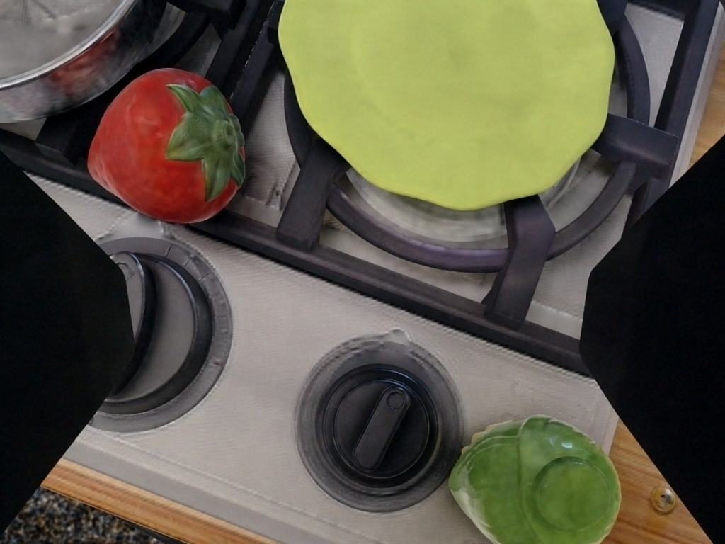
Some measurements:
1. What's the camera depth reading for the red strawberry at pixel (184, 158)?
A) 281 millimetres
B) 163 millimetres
B
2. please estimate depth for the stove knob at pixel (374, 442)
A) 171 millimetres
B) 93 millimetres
A
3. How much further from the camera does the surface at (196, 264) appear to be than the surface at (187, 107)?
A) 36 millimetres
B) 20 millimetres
A
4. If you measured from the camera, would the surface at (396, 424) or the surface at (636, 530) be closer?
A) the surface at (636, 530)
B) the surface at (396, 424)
B
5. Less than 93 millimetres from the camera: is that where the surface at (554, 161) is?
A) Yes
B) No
B
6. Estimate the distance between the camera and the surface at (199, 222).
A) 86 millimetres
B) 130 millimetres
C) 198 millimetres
C
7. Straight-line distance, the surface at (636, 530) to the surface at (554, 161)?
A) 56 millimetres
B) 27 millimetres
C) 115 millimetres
C
